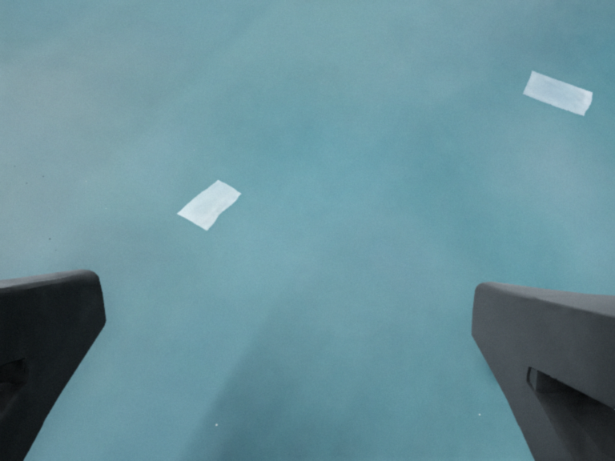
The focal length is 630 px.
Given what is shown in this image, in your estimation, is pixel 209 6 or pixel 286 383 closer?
pixel 286 383

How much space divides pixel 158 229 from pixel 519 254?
110 mm

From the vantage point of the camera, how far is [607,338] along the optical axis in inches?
2.80

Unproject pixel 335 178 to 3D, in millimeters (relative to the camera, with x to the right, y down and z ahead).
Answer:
(9, -16, 199)

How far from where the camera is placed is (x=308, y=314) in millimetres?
168

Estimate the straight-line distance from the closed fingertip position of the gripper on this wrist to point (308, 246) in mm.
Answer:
71

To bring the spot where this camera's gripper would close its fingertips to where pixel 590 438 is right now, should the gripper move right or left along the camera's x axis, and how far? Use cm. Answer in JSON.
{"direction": "right", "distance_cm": 4.3}

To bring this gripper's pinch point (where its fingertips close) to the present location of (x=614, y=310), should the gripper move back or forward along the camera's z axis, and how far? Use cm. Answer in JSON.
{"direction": "back", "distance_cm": 3.6}

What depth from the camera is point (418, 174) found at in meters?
0.21

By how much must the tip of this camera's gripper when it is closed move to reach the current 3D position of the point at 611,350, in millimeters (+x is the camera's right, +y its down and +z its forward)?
(38, 2, -40)

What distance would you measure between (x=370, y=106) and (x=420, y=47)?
46 millimetres

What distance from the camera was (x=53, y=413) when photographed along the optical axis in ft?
0.46

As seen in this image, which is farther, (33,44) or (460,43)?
(460,43)

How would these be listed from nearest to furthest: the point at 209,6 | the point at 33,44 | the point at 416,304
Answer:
the point at 416,304 → the point at 33,44 → the point at 209,6

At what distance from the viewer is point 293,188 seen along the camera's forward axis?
0.634ft

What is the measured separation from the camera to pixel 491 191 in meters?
0.21

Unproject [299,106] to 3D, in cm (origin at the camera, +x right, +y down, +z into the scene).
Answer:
(-0.3, -4.3, 21.6)

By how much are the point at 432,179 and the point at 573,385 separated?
133 mm

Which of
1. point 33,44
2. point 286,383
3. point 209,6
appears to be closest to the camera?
point 286,383

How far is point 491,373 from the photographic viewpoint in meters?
0.17

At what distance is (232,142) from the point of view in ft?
0.66

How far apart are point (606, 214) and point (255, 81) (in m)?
0.13

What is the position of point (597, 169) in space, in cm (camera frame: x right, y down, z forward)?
(10.6, -2.2, 22.8)

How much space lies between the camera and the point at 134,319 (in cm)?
15.7

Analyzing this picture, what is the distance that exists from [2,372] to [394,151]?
149mm

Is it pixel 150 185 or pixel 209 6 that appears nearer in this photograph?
pixel 150 185

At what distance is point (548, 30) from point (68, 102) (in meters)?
0.20
